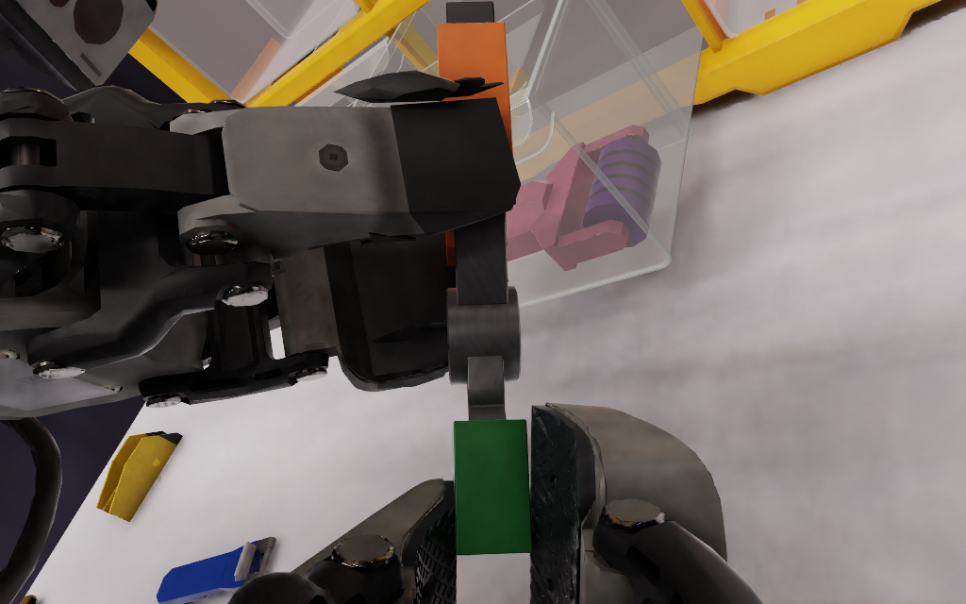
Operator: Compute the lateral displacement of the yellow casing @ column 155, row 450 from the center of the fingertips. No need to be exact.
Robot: Left 9 in
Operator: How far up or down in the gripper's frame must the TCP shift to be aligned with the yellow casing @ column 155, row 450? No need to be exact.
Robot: Down 5 in
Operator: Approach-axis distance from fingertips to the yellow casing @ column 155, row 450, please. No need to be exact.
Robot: 13 in
